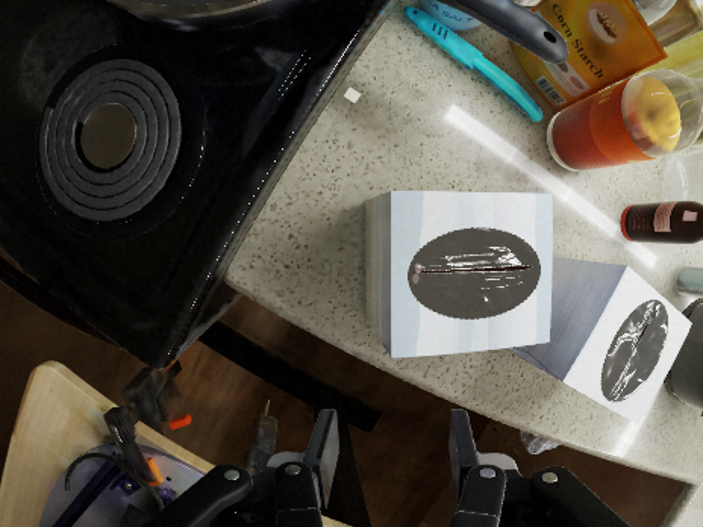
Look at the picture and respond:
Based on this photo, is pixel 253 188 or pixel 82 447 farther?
pixel 82 447

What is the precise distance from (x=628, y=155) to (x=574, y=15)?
0.132 m

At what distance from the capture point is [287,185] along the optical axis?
0.391 metres

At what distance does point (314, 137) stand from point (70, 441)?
1.627 feet

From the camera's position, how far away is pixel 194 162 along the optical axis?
33.4 cm

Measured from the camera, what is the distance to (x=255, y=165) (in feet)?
1.102

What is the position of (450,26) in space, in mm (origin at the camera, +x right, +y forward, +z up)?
(97, 382, 238)

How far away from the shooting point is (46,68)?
0.314m

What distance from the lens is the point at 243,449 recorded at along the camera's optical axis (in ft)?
4.249

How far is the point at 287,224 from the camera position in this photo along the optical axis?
0.394m

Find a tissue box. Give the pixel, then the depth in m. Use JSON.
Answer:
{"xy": [490, 255], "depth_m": 0.282}

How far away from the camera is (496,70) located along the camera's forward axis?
0.384m

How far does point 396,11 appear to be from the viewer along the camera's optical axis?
1.256 ft

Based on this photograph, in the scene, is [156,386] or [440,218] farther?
[156,386]

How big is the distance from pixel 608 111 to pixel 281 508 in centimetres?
35.3

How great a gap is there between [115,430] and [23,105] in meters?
0.351

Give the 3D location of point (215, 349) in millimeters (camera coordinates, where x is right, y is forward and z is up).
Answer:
(-378, 1160, -243)

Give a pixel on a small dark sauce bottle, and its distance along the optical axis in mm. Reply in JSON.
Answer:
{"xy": [664, 217], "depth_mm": 353}
